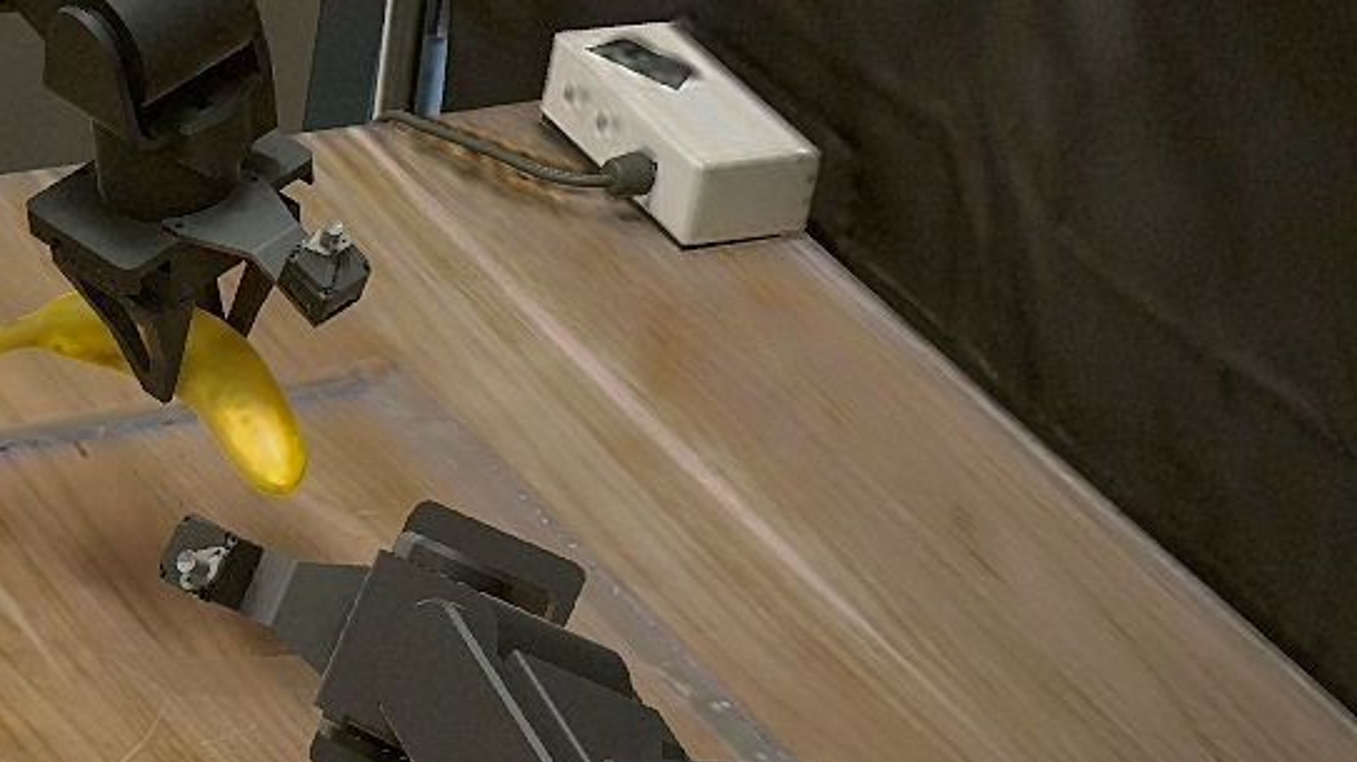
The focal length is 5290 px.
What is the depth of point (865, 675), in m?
2.22
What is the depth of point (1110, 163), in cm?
238.4
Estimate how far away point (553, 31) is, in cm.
271.3
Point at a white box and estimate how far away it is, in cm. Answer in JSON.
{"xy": [658, 108], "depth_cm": 253.7}
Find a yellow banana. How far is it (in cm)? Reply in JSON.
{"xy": [216, 383], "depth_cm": 212.9}
